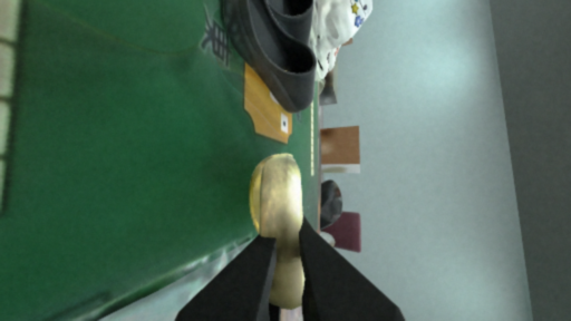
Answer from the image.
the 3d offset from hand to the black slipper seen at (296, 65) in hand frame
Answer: Right by 0.9 in, up by 4.4 in and forward by 15.5 in
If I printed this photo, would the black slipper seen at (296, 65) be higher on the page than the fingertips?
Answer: Yes
